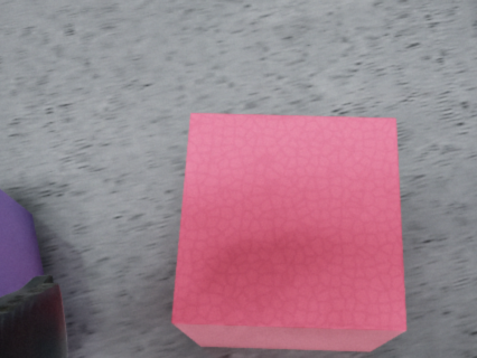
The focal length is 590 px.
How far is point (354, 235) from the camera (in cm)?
15.5
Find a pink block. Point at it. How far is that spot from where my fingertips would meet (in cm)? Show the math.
Where the fingertips would meet: at (285, 314), depth ≈ 12.2 cm
Pink block: at (267, 281), depth ≈ 15.0 cm
Forward = object depth - fingertip depth = 15.0 - 12.2 = 2.8 cm
Right of the fingertips ≈ -0.4 cm
Down from the fingertips ≈ -0.2 cm
Straight-line distance = √(forward² + right² + down²) = √(2.8² + (-0.4)² + (-0.2)²) = 2.8 cm
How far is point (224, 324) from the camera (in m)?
0.15
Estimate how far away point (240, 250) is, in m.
0.15
